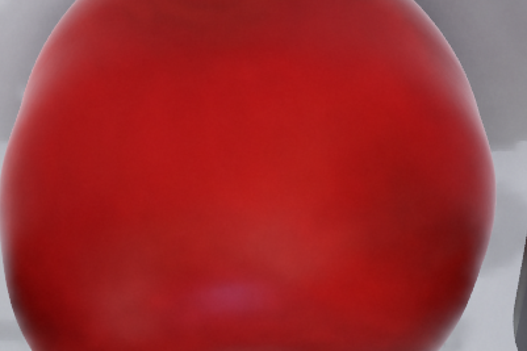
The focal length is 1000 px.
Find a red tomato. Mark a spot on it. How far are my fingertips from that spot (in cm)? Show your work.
Where the fingertips would meet: at (236, 216), depth ≈ 16.0 cm
Red tomato: at (312, 253), depth ≈ 12.2 cm
Forward = object depth − fingertip depth = 12.2 − 16.0 = -3.8 cm
Right of the fingertips ≈ 1.0 cm
Down from the fingertips ≈ 0.2 cm
Straight-line distance = √(forward² + right² + down²) = √((-3.8)² + 1.0² + 0.2²) = 3.9 cm
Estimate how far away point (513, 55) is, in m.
0.174
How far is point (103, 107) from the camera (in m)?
0.128
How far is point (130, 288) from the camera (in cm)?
12.3
